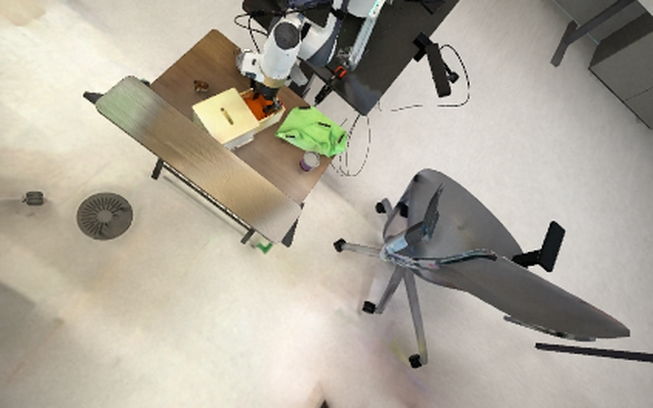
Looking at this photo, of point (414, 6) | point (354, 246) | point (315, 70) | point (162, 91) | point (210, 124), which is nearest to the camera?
point (210, 124)

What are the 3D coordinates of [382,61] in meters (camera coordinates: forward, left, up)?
(1.459, -0.221, 0.573)

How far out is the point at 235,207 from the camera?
1033 millimetres

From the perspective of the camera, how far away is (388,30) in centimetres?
151.6

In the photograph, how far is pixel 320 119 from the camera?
1.358 meters

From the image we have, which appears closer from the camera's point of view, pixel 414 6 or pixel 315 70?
pixel 315 70

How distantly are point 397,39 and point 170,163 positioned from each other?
1065 mm

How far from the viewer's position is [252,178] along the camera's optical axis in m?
1.074

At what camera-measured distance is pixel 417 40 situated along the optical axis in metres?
1.525

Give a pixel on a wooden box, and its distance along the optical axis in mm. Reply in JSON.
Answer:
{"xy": [210, 113], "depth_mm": 1097}

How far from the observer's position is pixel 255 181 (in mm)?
1075

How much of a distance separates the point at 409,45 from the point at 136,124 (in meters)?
1.125

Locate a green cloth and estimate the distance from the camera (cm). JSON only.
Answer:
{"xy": [326, 133], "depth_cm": 134.1}

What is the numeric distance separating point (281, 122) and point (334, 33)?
0.416 meters

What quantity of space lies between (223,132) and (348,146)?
1217 millimetres

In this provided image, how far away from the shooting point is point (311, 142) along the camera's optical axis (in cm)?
129.4

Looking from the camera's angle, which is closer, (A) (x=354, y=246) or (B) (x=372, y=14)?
(B) (x=372, y=14)

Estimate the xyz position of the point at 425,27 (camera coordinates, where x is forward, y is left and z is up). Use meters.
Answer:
(1.600, -0.431, 0.775)

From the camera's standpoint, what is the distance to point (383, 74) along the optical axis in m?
1.443
